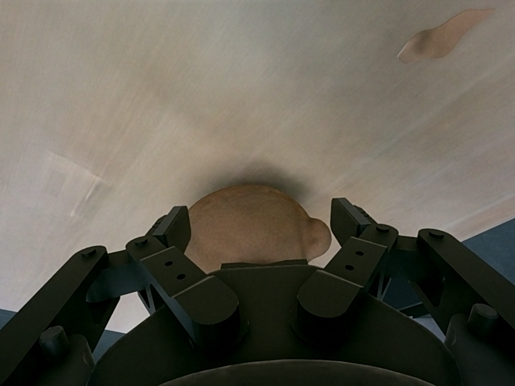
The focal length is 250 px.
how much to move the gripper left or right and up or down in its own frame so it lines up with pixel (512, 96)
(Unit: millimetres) 228 mm right and 70 mm up
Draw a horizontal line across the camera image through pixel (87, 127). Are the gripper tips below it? yes
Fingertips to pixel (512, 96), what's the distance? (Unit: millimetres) 255 mm
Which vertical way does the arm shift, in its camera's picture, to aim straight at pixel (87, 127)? up
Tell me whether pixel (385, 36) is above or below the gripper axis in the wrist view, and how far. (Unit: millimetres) 111 mm up
